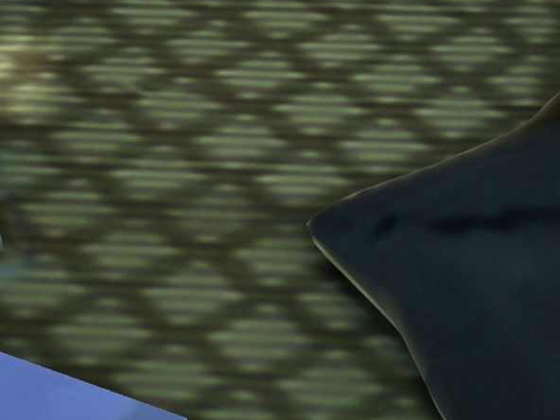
Query: Roughly how far is the spot at (466, 180) from the spot at (23, 381) in the actual scene?
(1) 2.4 inches (2) 4.7 inches (3) 1.3 inches
Result: (2)
Query: How far is the spot at (431, 216) from me, looking through this camera?
(1) 39.6 inches (2) 21.1 inches (3) 6.0 inches (4) 11.3 inches
Result: (2)
Query: How much is the distance from the spot at (524, 275) to the spot at (431, 216)?
(1) 2.1 inches (2) 3.8 inches (3) 0.6 inches (4) 1.1 inches
Result: (4)
